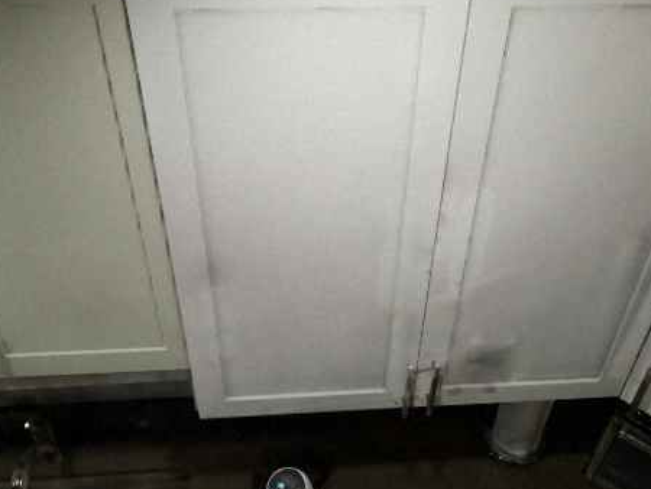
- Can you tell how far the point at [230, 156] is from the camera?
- 3.5 ft.
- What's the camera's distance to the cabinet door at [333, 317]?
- 4.3 ft.
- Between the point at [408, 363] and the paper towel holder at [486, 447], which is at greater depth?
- The paper towel holder at [486, 447].
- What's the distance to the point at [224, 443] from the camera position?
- 6.3 ft.
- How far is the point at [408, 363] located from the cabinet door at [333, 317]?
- 0.7 ft.
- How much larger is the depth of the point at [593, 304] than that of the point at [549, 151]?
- 0.8 ft.
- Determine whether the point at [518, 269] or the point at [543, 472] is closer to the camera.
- The point at [518, 269].
